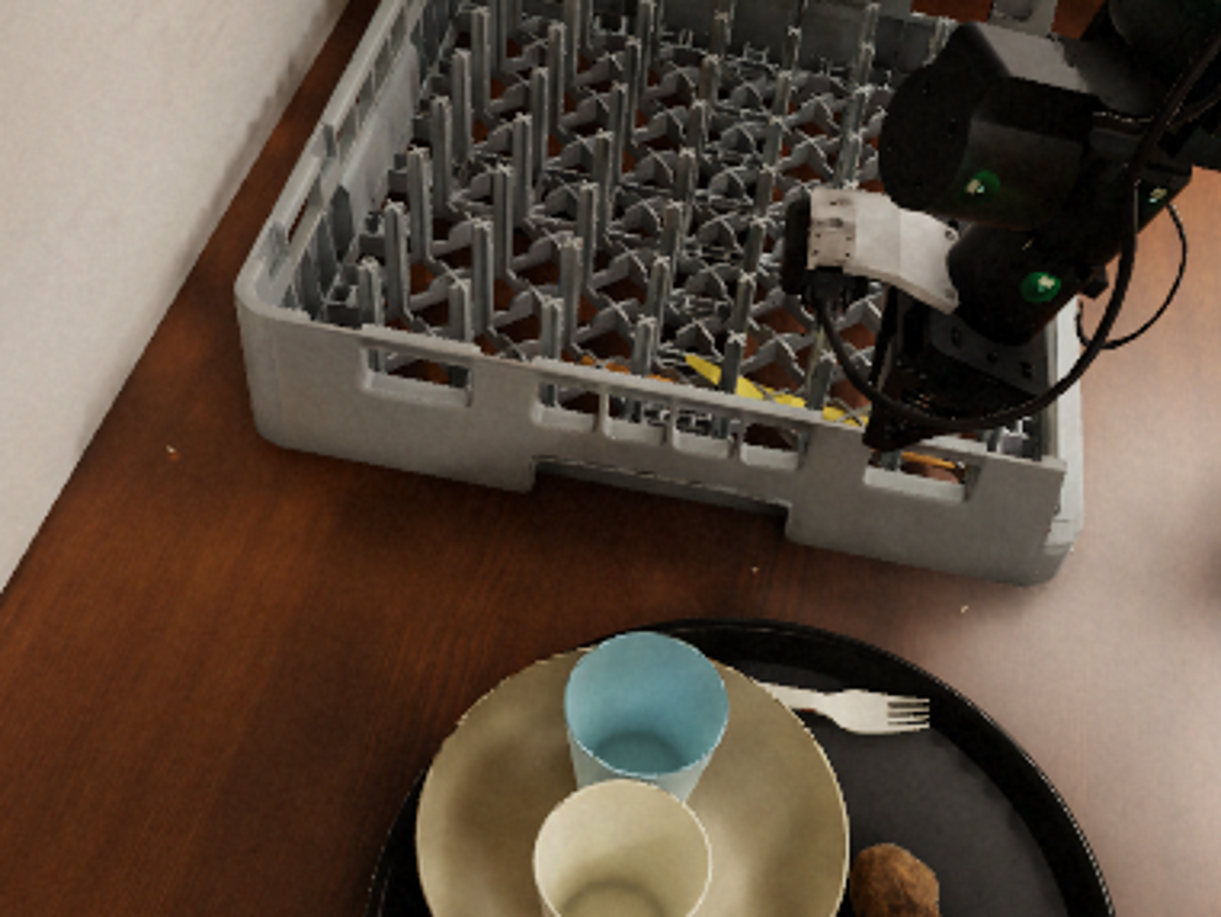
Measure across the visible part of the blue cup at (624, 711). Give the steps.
Real size ≈ 7.8 cm
Edges: (564, 702), (727, 727)
Apparent size = √((727 − 564)² + (727 − 702)²) = 165 px
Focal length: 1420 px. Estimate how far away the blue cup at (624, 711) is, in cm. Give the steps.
Depth = focal length × real size / apparent size = 1420 × 7.8 / 165 = 67.1 cm
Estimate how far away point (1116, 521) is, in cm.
89.7
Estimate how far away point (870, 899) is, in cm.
69.0
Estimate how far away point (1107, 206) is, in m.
0.58
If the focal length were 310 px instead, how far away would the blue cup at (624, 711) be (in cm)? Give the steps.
Depth = focal length × real size / apparent size = 310 × 7.8 / 165 = 14.7 cm
